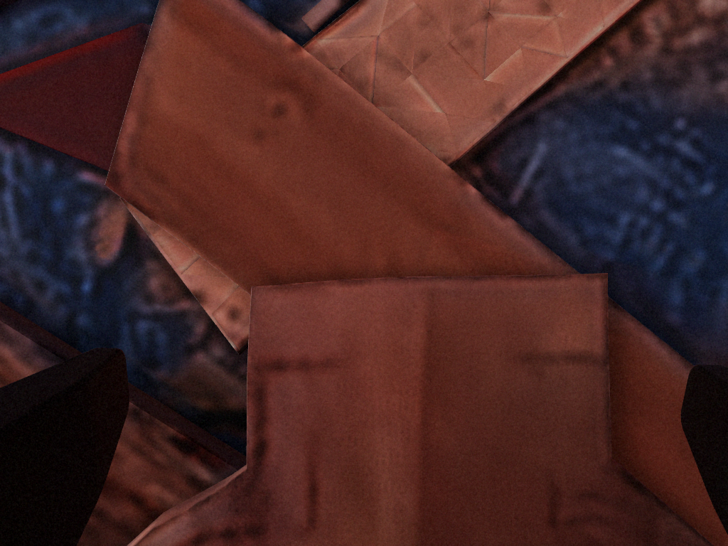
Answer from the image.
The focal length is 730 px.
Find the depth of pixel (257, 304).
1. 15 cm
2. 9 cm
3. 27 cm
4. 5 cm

1

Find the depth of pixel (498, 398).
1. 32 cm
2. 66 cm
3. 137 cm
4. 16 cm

4

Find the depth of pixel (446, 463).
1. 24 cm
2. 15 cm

2

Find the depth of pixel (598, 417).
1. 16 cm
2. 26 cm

1

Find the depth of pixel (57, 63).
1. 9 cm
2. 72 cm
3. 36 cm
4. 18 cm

4

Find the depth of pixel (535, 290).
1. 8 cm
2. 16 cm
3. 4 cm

2

